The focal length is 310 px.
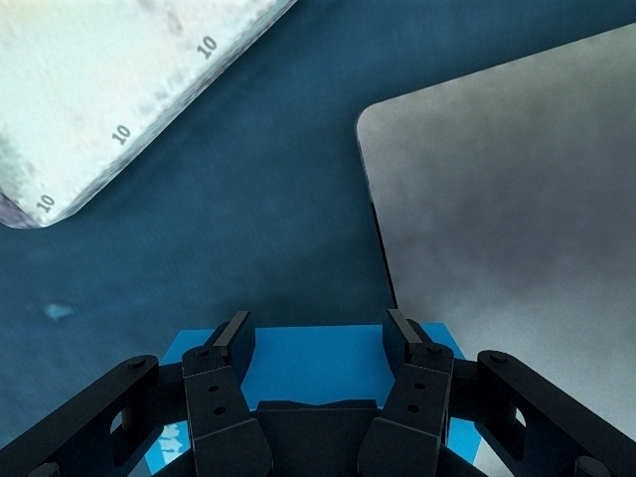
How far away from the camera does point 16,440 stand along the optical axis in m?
0.067

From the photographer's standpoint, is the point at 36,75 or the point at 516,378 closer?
the point at 516,378

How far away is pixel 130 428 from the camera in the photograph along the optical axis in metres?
0.094

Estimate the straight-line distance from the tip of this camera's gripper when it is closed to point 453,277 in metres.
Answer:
0.088

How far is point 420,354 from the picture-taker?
0.100 meters

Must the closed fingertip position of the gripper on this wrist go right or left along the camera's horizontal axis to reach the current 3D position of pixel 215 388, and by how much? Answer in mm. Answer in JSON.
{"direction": "left", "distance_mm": 26}

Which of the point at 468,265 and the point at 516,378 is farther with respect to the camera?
the point at 468,265

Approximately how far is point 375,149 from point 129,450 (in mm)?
149

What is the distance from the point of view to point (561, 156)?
0.156 meters

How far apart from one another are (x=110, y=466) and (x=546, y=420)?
10.8 centimetres

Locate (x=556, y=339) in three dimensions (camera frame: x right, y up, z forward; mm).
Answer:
(155, -66, 198)

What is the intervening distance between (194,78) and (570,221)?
0.674 feet

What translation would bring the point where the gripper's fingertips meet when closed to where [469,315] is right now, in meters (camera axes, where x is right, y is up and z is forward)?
(0.094, -0.004, 0.042)

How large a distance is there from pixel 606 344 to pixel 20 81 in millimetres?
351

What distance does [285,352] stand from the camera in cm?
14.5

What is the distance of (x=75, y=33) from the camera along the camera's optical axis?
0.124m

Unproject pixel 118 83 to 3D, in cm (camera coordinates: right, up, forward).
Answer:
(-8.5, 6.6, 13.1)

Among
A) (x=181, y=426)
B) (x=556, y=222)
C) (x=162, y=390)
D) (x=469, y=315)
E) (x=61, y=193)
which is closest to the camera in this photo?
(x=162, y=390)

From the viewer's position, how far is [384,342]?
145mm

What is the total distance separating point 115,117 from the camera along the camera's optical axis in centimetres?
13.6

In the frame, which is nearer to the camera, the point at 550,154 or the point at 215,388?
the point at 215,388

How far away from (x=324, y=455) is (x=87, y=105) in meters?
0.160

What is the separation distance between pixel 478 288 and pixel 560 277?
4.9 cm

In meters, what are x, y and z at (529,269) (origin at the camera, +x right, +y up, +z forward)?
(0.124, -0.018, 0.179)

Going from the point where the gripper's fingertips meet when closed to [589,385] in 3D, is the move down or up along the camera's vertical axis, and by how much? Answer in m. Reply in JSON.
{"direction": "down", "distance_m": 0.058}

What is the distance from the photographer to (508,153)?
15.5cm

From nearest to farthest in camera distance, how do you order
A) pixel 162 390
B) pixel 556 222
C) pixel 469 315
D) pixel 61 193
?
pixel 162 390 → pixel 61 193 → pixel 556 222 → pixel 469 315
